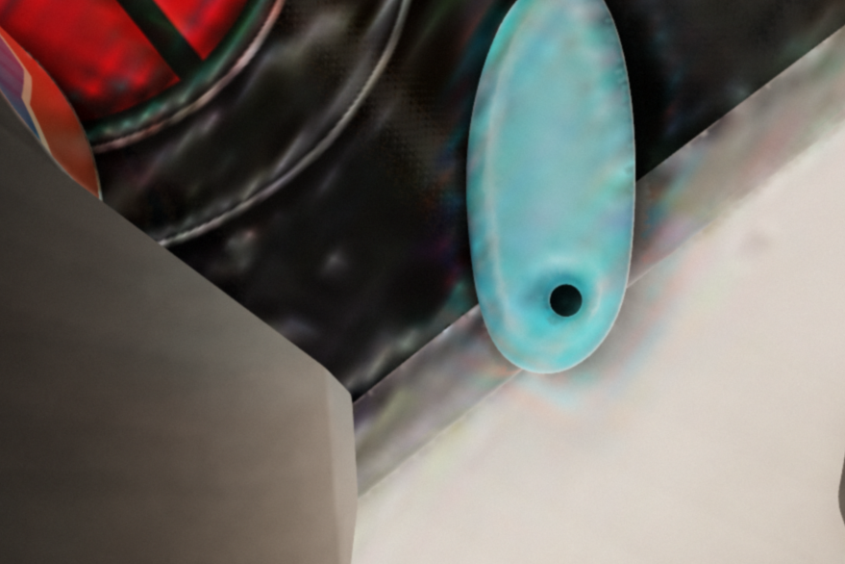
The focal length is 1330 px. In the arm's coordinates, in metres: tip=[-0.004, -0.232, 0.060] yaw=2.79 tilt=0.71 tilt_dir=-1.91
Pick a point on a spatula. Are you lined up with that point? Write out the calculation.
Spatula: pixel (554, 45)
Where the gripper would land if it went straight down: (568, 460)
Error right in the image ≈ -0.001 m
Error up in the image ≈ 0.047 m
Image right, in the arm's axes = (cos(yaw), sin(yaw)) = (cos(2.79), sin(2.79)) = (-0.939, 0.344)
Image up, in the arm's axes = (-sin(yaw), cos(yaw)) = (-0.344, -0.939)
Move = error right × image right + error up × image up = -0.001 × (-0.939, 0.344) + 0.047 × (-0.344, -0.939) = (-0.015, -0.044) m
New position = tip + move = (-0.004, -0.232) + (-0.015, -0.044) = (-0.019, -0.276) m
Length of the move = √((-0.015)² + (-0.044)²) = 0.046 m
Lined up (within 0.02 m)? 0.046 ≥ 0.02, so no
